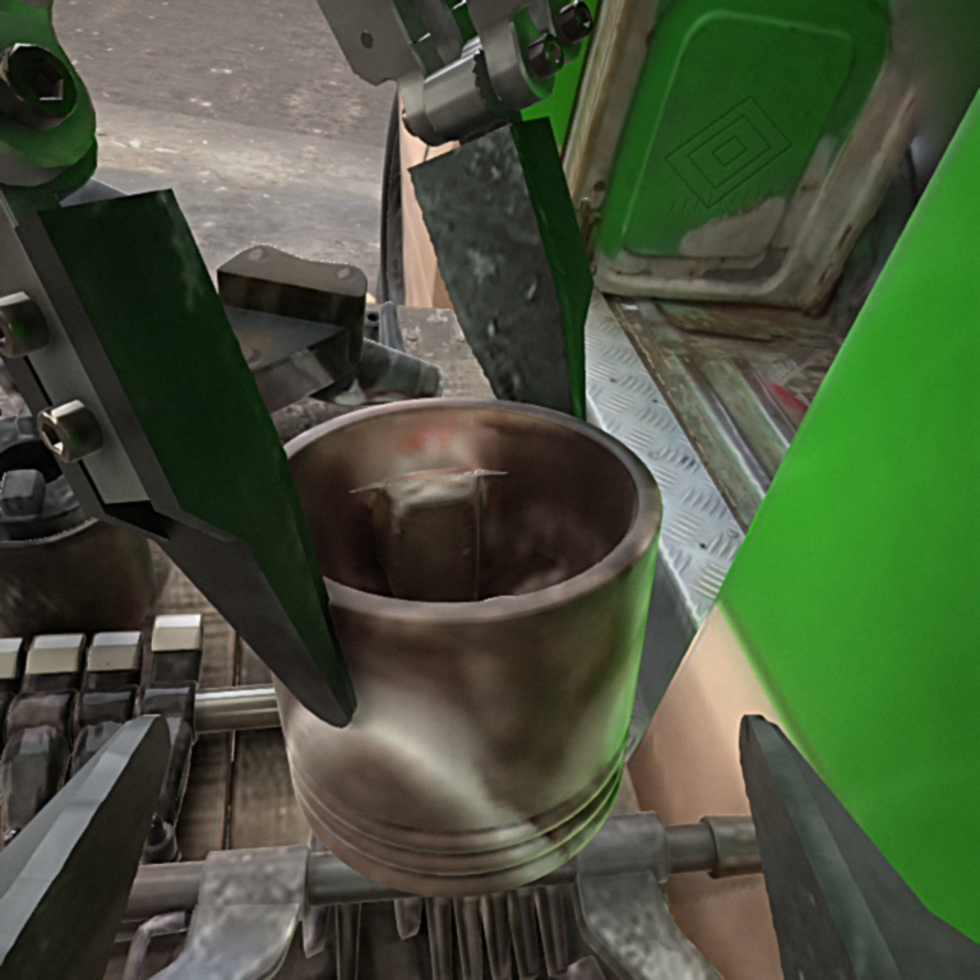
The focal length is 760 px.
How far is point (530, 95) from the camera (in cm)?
11.0
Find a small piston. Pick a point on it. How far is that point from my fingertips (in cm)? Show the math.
Where the fingertips would meet: pixel (453, 702), depth ≈ 10.3 cm
Small piston: pixel (535, 683), depth ≈ 8.7 cm
Ahead = object depth - fingertip depth = 8.7 - 10.3 = -1.6 cm
Right of the fingertips ≈ 1.0 cm
Down from the fingertips ≈ -0.7 cm
Distance = sqrt(ahead^2 + right^2 + down^2) = sqrt((-1.6)^2 + 1.0^2 + (-0.7)^2) = 2.0 cm
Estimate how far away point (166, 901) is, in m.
0.204
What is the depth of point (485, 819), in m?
0.098
